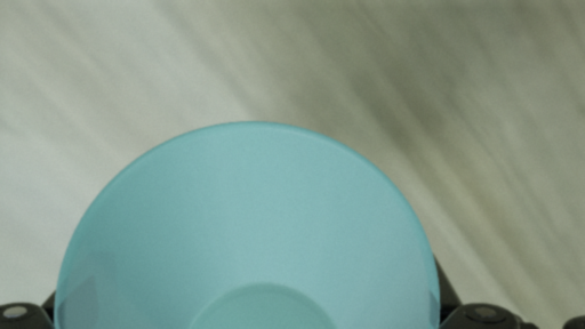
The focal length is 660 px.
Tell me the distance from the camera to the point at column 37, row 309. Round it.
12 cm.
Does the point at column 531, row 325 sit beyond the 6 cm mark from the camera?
Yes.
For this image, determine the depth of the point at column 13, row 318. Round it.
12 cm.
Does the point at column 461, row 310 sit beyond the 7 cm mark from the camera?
Yes.
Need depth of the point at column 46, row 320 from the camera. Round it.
12 cm.
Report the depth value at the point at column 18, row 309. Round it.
12 cm.
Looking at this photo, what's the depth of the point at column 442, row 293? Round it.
13 cm.
